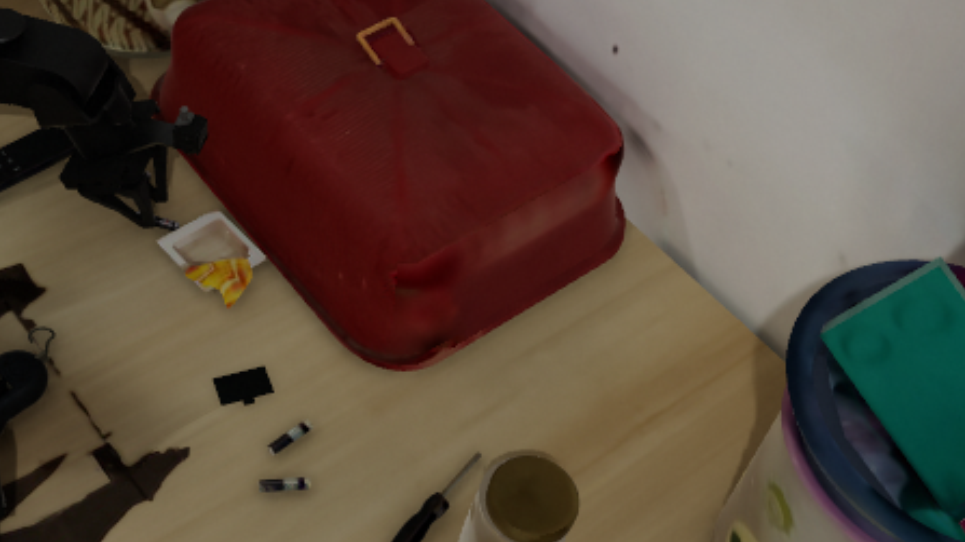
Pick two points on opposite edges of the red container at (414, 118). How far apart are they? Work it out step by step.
Actual span ~ 32.8 cm
Opposite edges: (261, 248), (519, 30)
Apparent span = sqrt((519 - 261)**2 + (248 - 30)**2) = 338 px
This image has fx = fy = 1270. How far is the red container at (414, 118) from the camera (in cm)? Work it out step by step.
Depth = focal length * actual span / apparent span = 1270 * 32.8 / 338 = 123.2 cm
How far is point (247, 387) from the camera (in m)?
1.133
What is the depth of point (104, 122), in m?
1.128
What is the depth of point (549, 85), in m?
1.191
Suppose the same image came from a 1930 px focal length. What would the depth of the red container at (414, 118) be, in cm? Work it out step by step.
Depth = focal length * actual span / apparent span = 1930 * 32.8 / 338 = 187.3 cm
